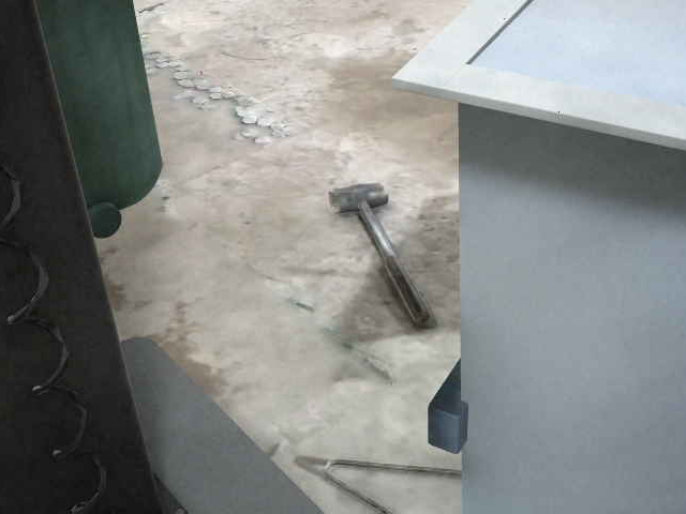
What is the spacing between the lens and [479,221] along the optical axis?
1.980 ft

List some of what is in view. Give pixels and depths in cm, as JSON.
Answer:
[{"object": "bent rod", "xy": [334, 463], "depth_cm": 113.1}, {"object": "hammer", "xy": [411, 295], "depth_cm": 133.9}]

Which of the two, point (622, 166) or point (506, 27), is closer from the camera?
point (622, 166)

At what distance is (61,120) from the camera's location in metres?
0.74

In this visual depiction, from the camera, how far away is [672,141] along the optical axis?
1.551 ft

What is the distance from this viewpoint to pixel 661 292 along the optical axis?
56.4 cm

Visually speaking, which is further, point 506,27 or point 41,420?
point 41,420

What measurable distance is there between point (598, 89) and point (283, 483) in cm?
66.6

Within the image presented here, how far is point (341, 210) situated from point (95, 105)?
46.7 centimetres

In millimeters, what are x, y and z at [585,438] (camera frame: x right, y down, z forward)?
(164, 123, 660)

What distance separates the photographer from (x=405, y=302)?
1.34 m

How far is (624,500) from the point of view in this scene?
0.67 meters

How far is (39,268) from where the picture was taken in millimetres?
727

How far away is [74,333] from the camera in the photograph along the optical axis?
83.3 cm

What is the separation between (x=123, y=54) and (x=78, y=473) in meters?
0.53

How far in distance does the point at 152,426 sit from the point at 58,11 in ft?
1.59

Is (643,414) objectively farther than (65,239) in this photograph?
No

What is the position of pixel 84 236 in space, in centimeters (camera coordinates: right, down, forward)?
(-20.9, -1.7, 79.5)
